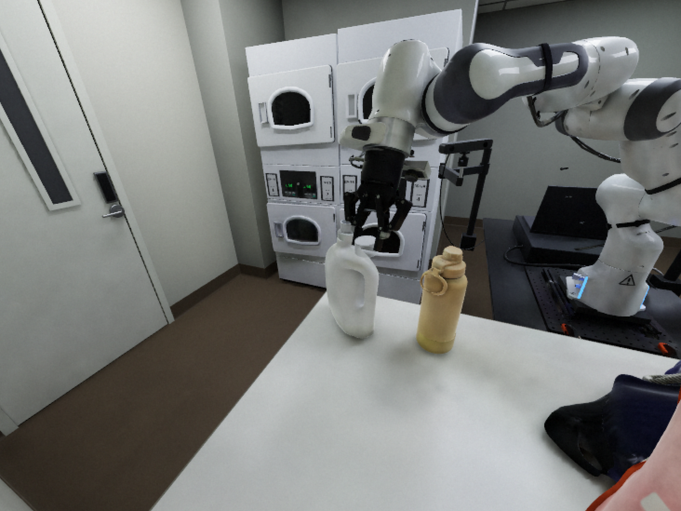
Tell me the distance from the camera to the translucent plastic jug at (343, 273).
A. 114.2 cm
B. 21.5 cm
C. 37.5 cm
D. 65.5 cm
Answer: D.
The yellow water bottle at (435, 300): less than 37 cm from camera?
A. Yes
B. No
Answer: B.
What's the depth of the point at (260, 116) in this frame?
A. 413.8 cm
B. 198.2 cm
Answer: B.
